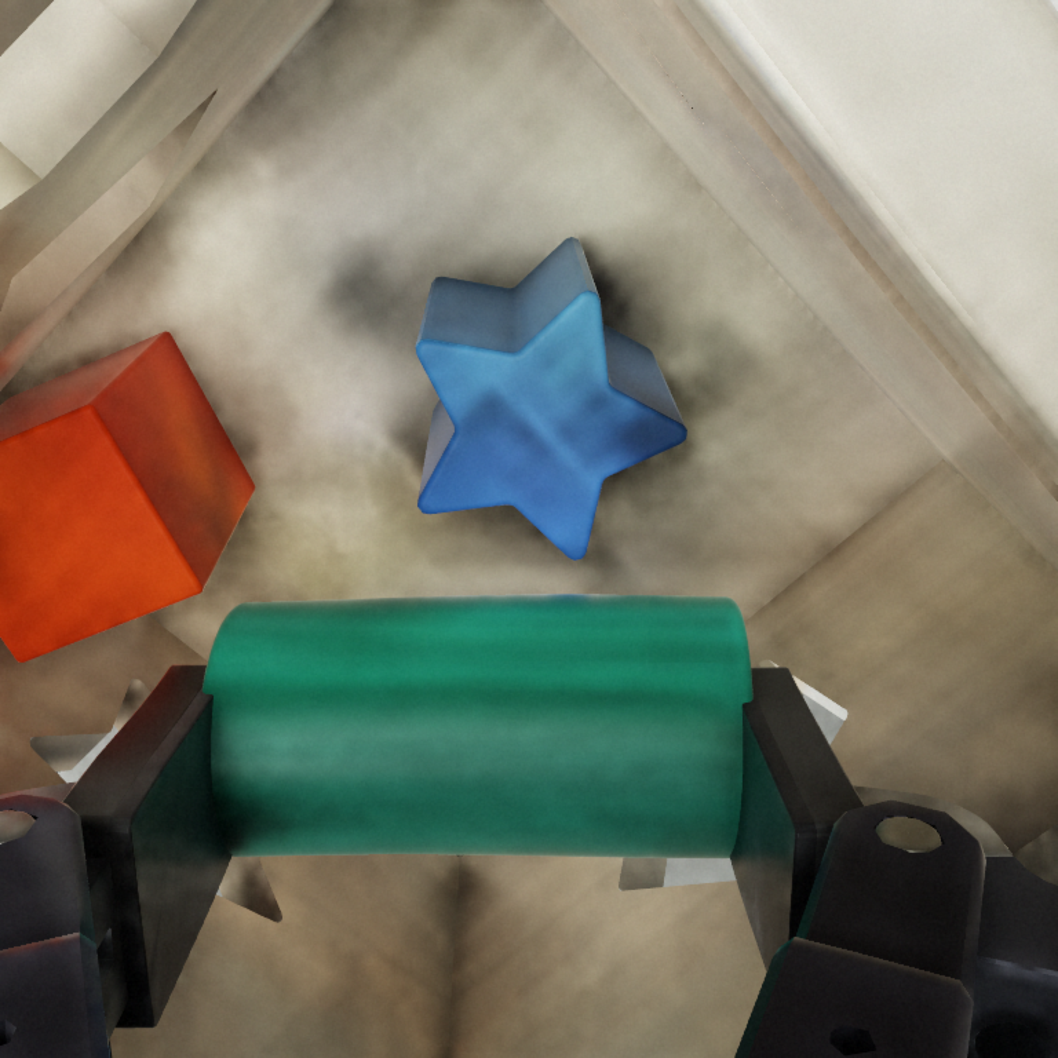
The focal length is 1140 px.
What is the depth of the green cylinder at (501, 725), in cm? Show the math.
True size ≈ 5.7 cm
Endpoints: (212, 724), (742, 726)
Size in pixels = sqrt((742 - 212)^2 + (726 - 724)^2) = 530 px
Depth = focal length * true size / size in pixels = 1140 * 5.7 / 530 = 12.3 cm
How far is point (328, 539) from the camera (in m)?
0.199
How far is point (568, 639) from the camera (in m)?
0.128
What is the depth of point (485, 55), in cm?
16.7
